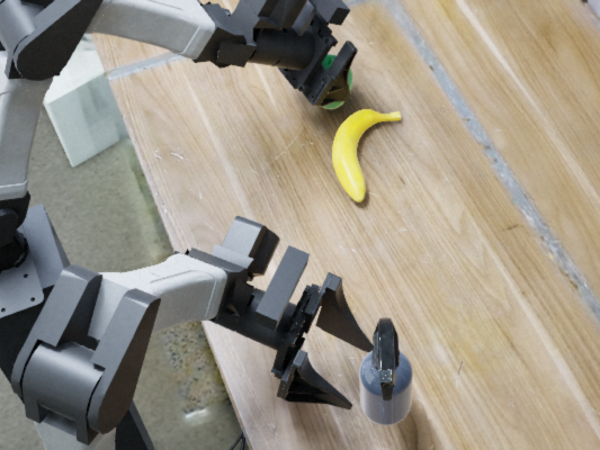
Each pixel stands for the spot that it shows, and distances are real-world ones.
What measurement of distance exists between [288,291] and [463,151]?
48.9cm

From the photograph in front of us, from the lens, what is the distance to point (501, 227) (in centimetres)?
144.2

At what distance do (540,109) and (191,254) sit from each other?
651mm

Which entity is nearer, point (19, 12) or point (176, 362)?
point (19, 12)

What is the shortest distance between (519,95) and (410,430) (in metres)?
0.559

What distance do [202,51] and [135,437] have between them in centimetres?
82.1

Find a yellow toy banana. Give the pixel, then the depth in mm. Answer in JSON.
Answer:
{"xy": [355, 125], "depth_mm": 1518}

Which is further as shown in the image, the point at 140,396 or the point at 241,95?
the point at 140,396

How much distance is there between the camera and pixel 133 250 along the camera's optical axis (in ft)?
8.252

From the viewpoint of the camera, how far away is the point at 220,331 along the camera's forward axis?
138.0cm

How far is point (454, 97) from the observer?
5.174 feet

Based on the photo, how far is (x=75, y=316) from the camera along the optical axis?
36.92 inches

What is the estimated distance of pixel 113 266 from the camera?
2.494 metres

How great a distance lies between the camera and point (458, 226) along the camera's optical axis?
1.447 meters

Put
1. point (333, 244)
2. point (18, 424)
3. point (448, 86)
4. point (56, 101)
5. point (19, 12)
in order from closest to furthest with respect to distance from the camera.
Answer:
1. point (19, 12)
2. point (333, 244)
3. point (448, 86)
4. point (18, 424)
5. point (56, 101)

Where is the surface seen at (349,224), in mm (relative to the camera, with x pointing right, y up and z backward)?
(68, 1, -1461)

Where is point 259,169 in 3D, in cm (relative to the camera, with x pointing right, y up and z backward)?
(-5.8, 8.0, -152.5)

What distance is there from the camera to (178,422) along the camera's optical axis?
88.94 inches
